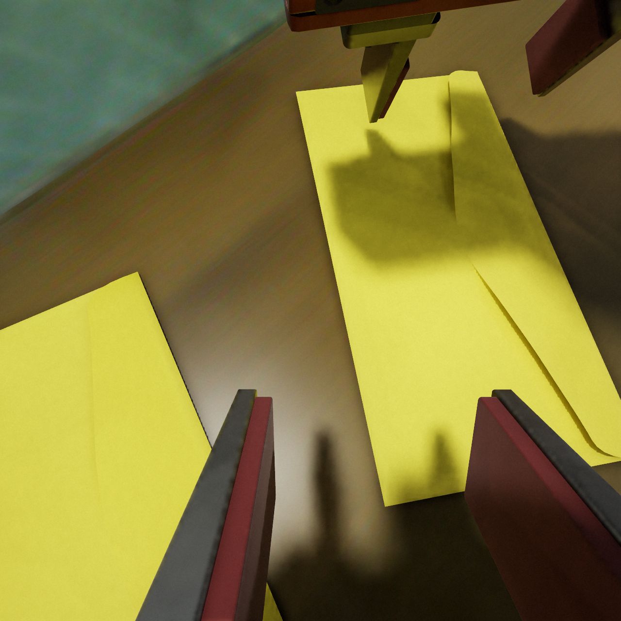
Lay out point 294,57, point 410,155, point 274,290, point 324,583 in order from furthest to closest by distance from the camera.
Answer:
point 294,57, point 410,155, point 274,290, point 324,583

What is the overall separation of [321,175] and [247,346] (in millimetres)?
97

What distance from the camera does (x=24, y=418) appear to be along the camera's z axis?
16.9 cm

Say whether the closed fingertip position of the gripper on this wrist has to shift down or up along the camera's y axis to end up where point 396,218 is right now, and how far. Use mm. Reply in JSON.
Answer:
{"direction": "up", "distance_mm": 73}

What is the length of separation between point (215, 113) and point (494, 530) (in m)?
0.239

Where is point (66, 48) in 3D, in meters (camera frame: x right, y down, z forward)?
(-0.108, -0.116, 0.183)

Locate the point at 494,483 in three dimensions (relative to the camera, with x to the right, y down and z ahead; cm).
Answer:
(3.1, 2.9, 6.9)

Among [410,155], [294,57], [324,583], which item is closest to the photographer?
[324,583]

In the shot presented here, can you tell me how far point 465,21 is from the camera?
268mm

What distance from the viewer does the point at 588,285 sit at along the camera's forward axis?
202 mm

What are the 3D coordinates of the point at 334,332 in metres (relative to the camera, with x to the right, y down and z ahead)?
(0.011, 0.010, 0.191)

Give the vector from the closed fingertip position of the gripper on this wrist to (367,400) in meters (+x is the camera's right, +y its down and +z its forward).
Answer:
(0.012, 0.011, 0.096)

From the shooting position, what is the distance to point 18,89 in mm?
179

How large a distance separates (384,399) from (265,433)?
0.118m

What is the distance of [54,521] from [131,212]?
14.0cm

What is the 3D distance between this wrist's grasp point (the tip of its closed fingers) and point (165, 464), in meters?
0.114

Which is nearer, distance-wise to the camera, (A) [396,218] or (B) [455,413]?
(B) [455,413]

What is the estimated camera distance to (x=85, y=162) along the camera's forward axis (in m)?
0.221

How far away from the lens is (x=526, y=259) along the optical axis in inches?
7.89

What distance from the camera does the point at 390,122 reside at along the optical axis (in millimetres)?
229

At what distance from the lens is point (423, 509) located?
165mm

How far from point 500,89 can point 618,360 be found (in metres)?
0.168

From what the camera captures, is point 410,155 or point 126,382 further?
point 410,155

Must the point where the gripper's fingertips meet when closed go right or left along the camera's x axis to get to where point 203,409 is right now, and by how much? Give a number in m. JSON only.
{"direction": "left", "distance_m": 0.058}

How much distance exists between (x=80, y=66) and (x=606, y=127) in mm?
281

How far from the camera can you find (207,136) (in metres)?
0.229

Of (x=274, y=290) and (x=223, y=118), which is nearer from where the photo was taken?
(x=274, y=290)
